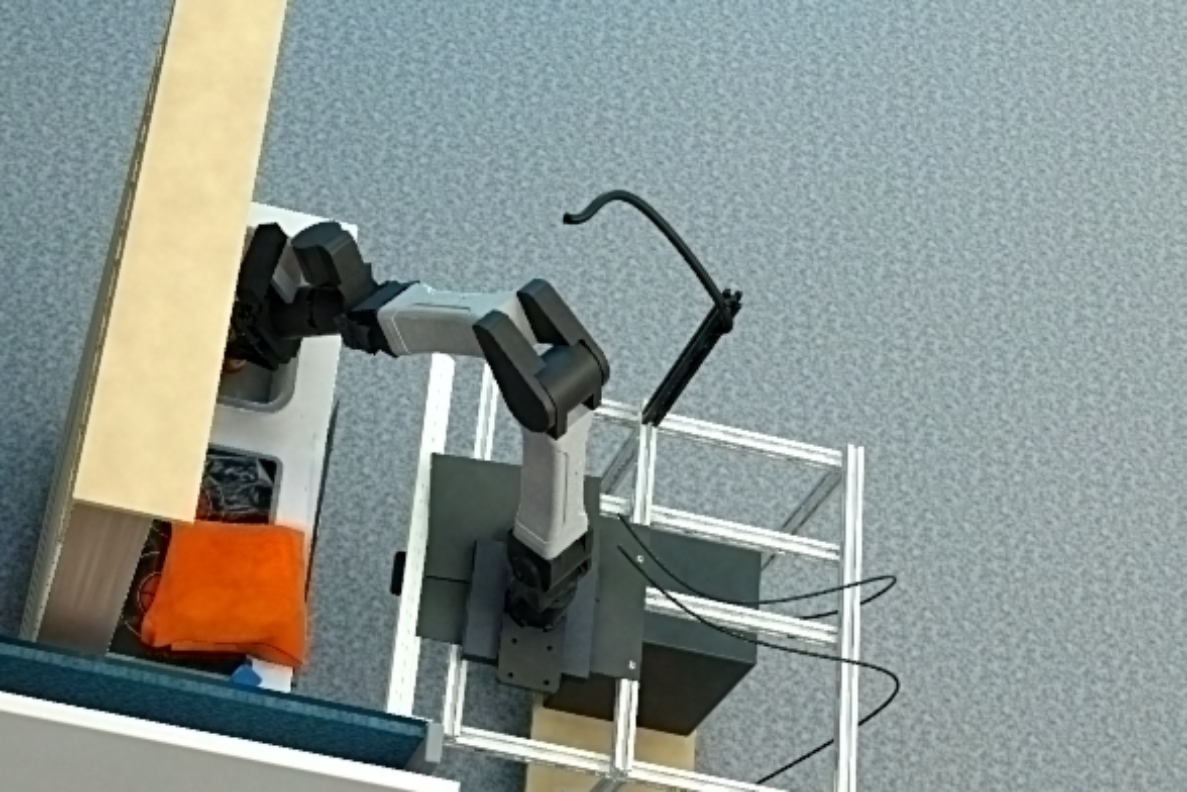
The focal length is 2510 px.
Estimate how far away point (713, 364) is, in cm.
373.7
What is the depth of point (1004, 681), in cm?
358.8
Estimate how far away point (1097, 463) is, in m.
3.811
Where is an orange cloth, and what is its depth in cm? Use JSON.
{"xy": [202, 560], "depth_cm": 267.2}
